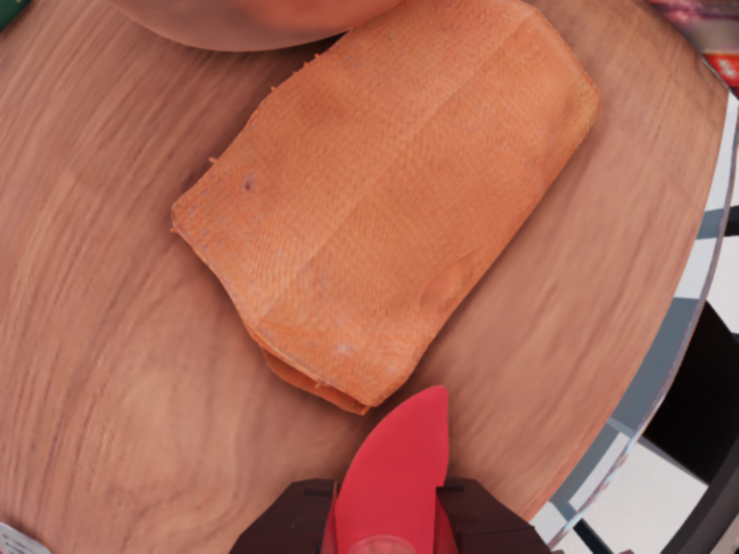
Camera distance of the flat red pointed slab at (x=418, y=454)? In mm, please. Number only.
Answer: 77
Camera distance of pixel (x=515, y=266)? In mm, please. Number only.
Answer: 88
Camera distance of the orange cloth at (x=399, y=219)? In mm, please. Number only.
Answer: 73
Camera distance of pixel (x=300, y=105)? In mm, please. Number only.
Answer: 77
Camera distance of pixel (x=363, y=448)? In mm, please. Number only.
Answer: 78
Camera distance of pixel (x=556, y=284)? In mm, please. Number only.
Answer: 88
